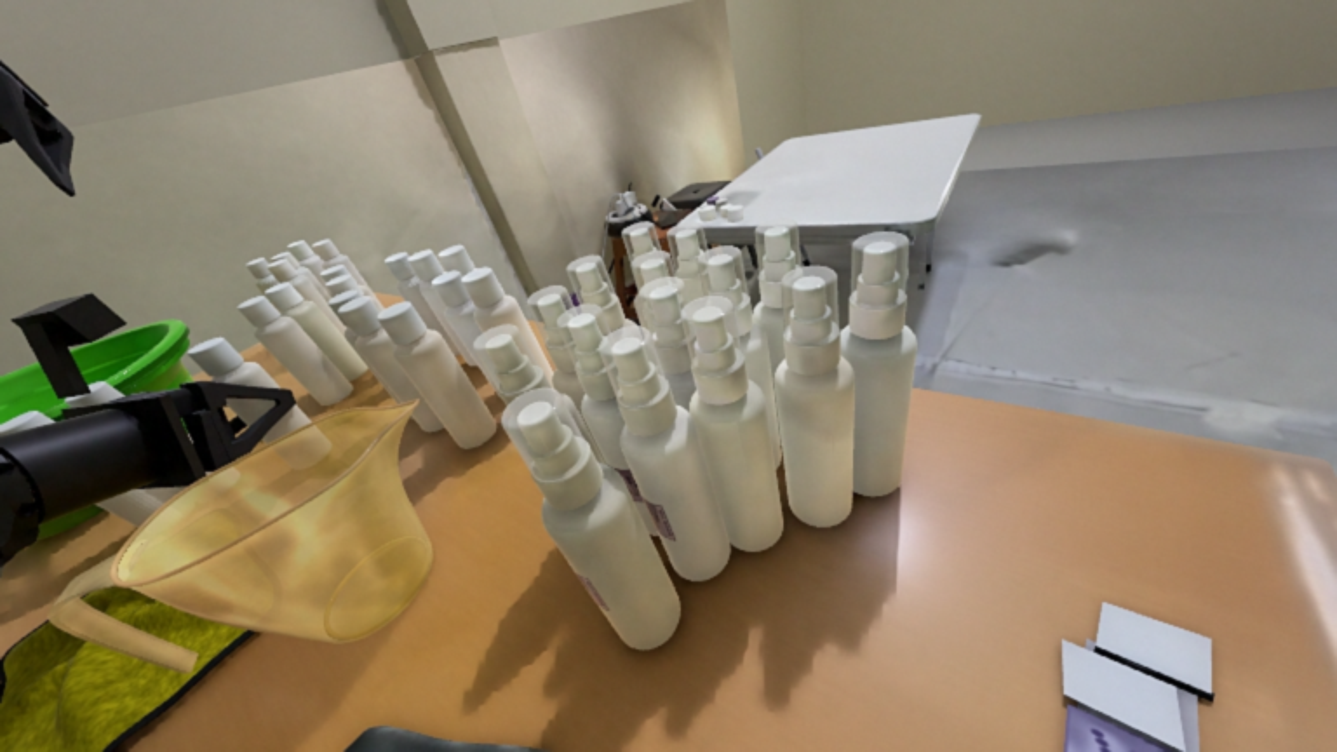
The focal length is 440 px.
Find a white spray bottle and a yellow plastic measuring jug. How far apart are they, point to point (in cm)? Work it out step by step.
White spray bottle: pixel (805, 392), depth ≈ 19.7 cm
Yellow plastic measuring jug: pixel (347, 554), depth ≈ 23.2 cm
Gap in the image plane ≈ 24.6 cm
Depth gap = 23.2 - 19.7 = 3.5 cm
Distance = √(gap in the image plane² + depth gap²) = √(24.6² + 3.5²) = 24.8 cm
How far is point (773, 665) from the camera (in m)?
0.21
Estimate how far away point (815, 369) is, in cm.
19.3
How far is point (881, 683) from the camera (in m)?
0.19
